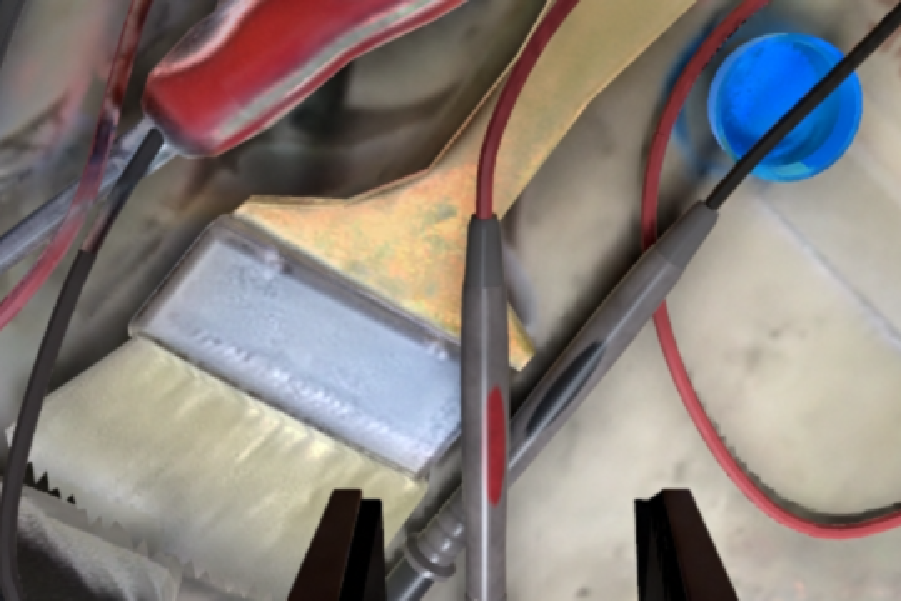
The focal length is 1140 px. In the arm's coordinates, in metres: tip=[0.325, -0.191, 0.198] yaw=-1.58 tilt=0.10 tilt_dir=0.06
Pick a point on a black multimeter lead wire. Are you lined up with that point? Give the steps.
Black multimeter lead wire: at (736, 177)
Spot straight below the gripper: (512, 357)
Gap right in the image ≈ 0.048 m
Gap up in the image ≈ 0.044 m
Image right, in the arm's axes = (cos(yaw), sin(yaw)) = (cos(-1.58), sin(-1.58)) = (-0.009, -1.000)
Image up, in the arm's axes = (-sin(yaw), cos(yaw)) = (1.000, -0.009)
Move = gap right × image right + gap up × image up = 0.048 × (-0.009, -1.000) + 0.044 × (1.000, -0.009) = (0.044, -0.048) m
Target = tip + move = (0.325, -0.191) + (0.044, -0.048) = (0.369, -0.239) m
Distance to move = √(0.044² + (-0.048)²) = 0.065 m
Lined up (within 0.02 m)? 0.065 ≥ 0.02, so no
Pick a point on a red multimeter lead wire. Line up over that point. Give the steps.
Red multimeter lead wire: at (744, 486)
Spot straight below the gripper: (512, 357)
Gap right in the image ≈ 0.055 m
Gap up in the image ≈ -0.030 m
Image right, in the arm's axes = (cos(yaw), sin(yaw)) = (cos(-1.58), sin(-1.58)) = (-0.009, -1.000)
Image up, in the arm's axes = (-sin(yaw), cos(yaw)) = (1.000, -0.009)
Move = gap right × image right + gap up × image up = 0.055 × (-0.009, -1.000) + (-0.030) × (1.000, -0.009) = (-0.030, -0.055) m
Target = tip + move = (0.325, -0.191) + (-0.030, -0.055) = (0.295, -0.246) m
Distance to move = √((-0.030)² + (-0.055)²) = 0.063 m
Lined up before the move (within 0.02 m)? 0.063 ≥ 0.02, so no
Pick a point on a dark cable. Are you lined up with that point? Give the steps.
Dark cable: at (7, 533)
Spot straight below the gripper: (512, 357)
Gap right in the image ≈ -0.095 m
Gap up in the image ≈ -0.016 m
Image right, in the arm's axes = (cos(yaw), sin(yaw)) = (cos(-1.58), sin(-1.58)) = (-0.009, -1.000)
Image up, in the arm's axes = (-sin(yaw), cos(yaw)) = (1.000, -0.009)
Move = gap right × image right + gap up × image up = -0.095 × (-0.009, -1.000) + (-0.016) × (1.000, -0.009) = (-0.015, 0.095) m
Target = tip + move = (0.325, -0.191) + (-0.015, 0.095) = (0.310, -0.096) m
Distance to move = √((-0.015)² + 0.095²) = 0.096 m
Lined up (within 0.02 m)? 0.096 ≥ 0.02, so no
